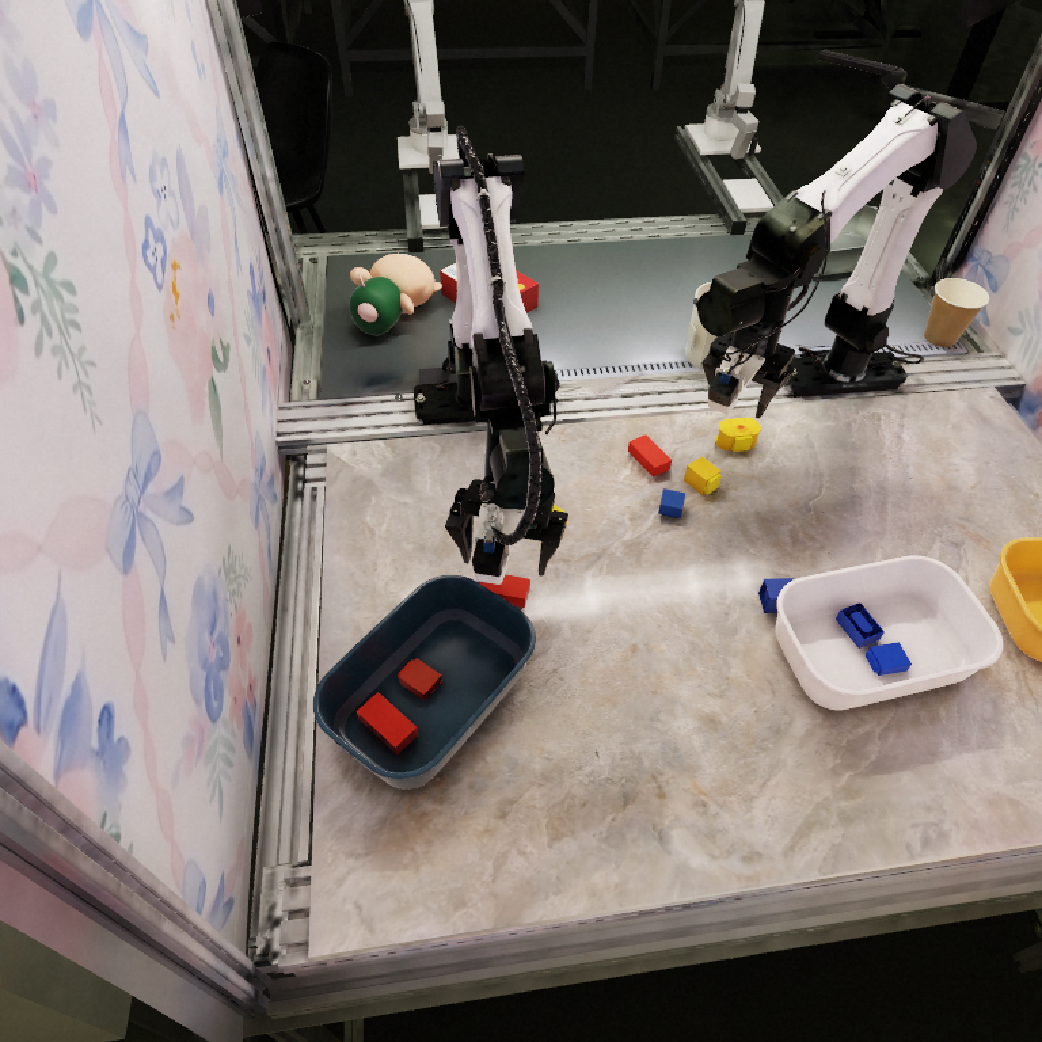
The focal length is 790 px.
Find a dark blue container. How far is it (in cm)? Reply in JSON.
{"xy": [464, 622], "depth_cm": 98.6}
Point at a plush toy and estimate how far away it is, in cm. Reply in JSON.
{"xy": [404, 284], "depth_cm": 134.5}
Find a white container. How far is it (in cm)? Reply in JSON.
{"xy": [940, 639], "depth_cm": 98.8}
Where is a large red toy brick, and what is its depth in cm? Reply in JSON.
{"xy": [395, 740], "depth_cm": 85.6}
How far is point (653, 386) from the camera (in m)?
1.30
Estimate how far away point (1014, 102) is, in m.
1.26
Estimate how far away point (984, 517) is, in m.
1.13
